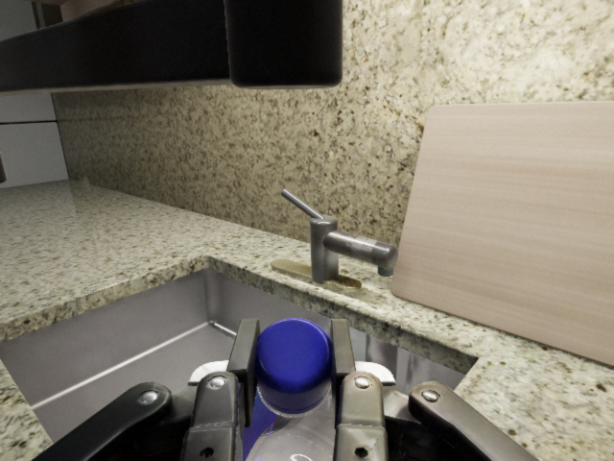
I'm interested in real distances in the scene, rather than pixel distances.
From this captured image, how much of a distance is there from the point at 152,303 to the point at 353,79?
56.7cm

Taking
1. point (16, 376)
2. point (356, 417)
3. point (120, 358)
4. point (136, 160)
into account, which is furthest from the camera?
point (136, 160)

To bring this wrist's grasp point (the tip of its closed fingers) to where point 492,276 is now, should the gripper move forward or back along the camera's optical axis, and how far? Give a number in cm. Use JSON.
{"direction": "forward", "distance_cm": 36.6}

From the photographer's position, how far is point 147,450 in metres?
0.109

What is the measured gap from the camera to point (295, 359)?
143mm

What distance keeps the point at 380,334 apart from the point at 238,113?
0.613 metres

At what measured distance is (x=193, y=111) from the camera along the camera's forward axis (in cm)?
104.6

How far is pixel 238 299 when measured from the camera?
82.1 centimetres

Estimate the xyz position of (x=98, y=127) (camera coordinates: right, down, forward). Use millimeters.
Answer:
(-771, -381, 1473)

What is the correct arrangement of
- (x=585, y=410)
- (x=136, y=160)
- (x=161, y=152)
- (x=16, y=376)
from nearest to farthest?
1. (x=585, y=410)
2. (x=16, y=376)
3. (x=161, y=152)
4. (x=136, y=160)

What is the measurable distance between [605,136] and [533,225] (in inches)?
4.96

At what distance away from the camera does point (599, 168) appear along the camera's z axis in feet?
1.530

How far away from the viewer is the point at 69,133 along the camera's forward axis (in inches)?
66.43

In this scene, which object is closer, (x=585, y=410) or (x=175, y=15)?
(x=175, y=15)

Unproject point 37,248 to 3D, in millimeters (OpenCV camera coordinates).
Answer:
(-607, 40, 900)

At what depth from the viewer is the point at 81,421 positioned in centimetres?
62.3

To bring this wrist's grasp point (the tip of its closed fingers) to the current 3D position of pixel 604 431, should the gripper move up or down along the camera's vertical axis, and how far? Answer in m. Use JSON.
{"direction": "down", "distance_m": 0.137}

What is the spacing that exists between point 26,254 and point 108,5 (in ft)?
2.718

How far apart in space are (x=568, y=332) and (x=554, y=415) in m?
0.127

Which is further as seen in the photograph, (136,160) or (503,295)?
(136,160)

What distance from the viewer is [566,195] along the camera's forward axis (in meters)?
0.485

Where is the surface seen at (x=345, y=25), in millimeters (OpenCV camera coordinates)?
(67, -351, 683)

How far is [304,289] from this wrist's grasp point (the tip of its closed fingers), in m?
0.497

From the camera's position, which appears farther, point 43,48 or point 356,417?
point 43,48

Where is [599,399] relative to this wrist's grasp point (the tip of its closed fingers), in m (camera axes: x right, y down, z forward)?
(0.299, 0.124, 0.237)

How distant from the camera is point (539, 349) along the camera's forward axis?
48.2cm

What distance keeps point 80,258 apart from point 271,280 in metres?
0.426
